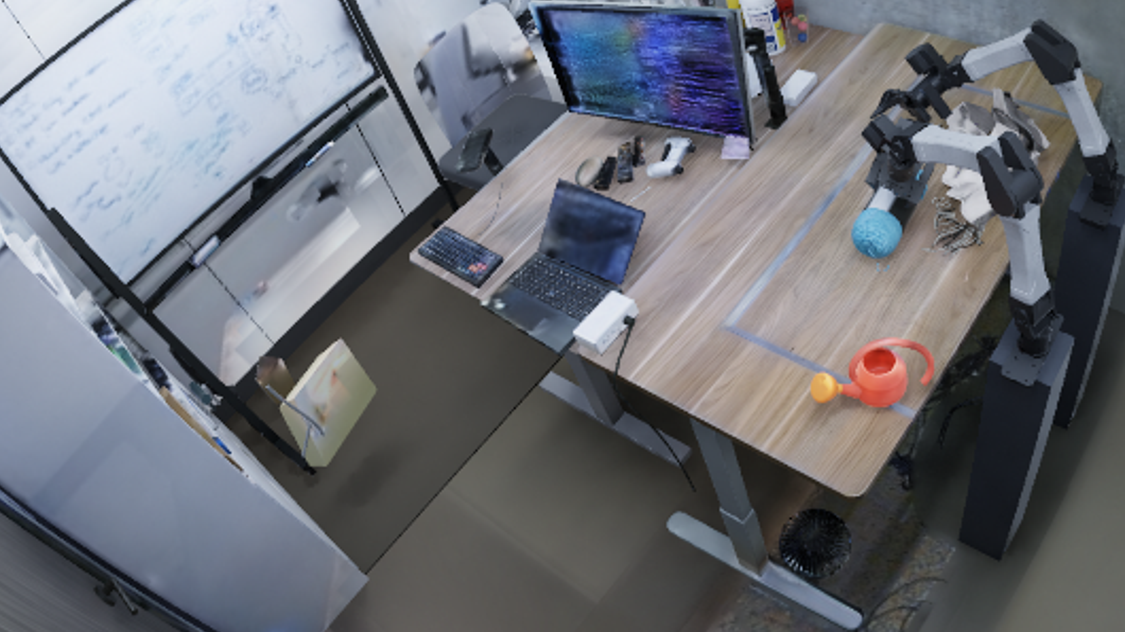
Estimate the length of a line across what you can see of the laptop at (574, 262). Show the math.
Real span ≈ 40.3 cm
Edges: (528, 336), (614, 199)
Span in the image = √((614 − 528)² + (336 − 199)²) = 162 px
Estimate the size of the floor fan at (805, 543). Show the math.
Real span ≈ 20.4 cm
Edges: (779, 543), (850, 543)
Span in the image = 850 − 779 = 71 px
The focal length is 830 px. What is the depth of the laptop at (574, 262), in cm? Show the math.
Distance from the camera = focal length × real span ÷ span in the image = 830 × 40.3 ÷ 162 = 206.5 cm
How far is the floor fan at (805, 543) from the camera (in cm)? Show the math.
Distance from the camera = focal length × real span ÷ span in the image = 830 × 20.4 ÷ 71 = 238.5 cm
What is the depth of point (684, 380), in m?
1.727
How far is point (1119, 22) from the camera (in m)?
1.788
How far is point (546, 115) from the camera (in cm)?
284.7
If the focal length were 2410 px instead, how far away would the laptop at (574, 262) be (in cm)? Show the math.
Distance from the camera = focal length × real span ÷ span in the image = 2410 × 40.3 ÷ 162 = 599.5 cm
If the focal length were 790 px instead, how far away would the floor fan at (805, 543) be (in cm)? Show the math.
Distance from the camera = focal length × real span ÷ span in the image = 790 × 20.4 ÷ 71 = 227.0 cm
